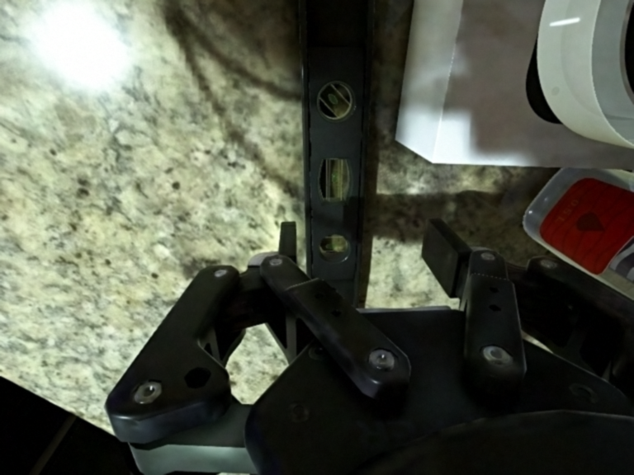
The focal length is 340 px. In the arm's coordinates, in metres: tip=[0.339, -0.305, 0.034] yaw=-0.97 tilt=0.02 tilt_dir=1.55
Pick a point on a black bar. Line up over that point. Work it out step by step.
Black bar: at (323, 63)
Where the gripper would land: (346, 198)
Gap right in the image: about -0.015 m
Gap up in the image: about 0.078 m
Image right, in the arm's axes = (cos(yaw), sin(yaw)) = (cos(-0.97), sin(-0.97)) = (0.565, -0.825)
Image up, in the arm's axes = (-sin(yaw), cos(yaw)) = (0.825, 0.565)
Move = gap right * image right + gap up * image up = -0.015 * (0.565, -0.825) + 0.078 * (0.825, 0.565) = (0.056, 0.056) m
Goal = tip + move = (0.339, -0.305) + (0.056, 0.056) = (0.395, -0.249) m
Distance to move = sqrt(0.056^2 + 0.056^2) = 0.079 m
Lined up already (within 0.02 m)? 0.079 >= 0.02, so no
